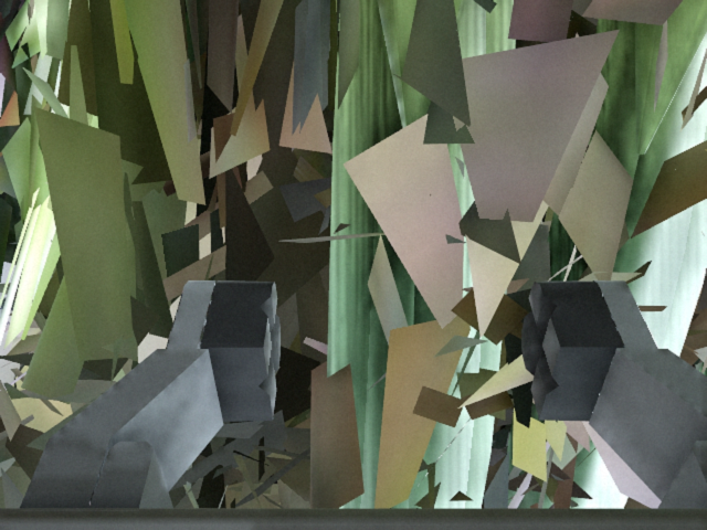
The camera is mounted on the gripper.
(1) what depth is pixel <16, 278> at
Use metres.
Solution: 0.176 m from the camera.
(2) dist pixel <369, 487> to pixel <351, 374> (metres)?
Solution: About 0.037 m, straight-line.
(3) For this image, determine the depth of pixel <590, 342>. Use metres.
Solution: 0.099 m.
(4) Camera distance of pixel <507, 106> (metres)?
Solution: Roughly 0.115 m.
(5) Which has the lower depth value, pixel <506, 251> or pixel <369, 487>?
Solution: It's pixel <506, 251>.
